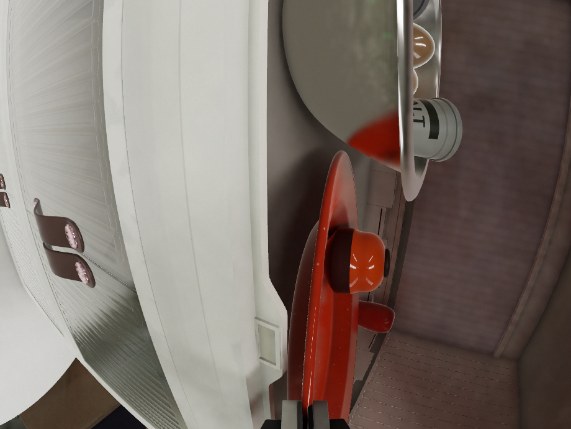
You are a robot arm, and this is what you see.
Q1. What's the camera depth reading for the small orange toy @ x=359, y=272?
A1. 8.8 inches

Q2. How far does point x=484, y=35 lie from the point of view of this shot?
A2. 9.4 inches

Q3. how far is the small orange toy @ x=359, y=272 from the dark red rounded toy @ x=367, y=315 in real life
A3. 6.9 inches

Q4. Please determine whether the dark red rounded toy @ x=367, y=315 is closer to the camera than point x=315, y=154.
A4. No

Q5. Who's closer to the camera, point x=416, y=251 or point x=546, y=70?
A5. Point x=546, y=70

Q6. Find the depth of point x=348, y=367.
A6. 11.3 inches

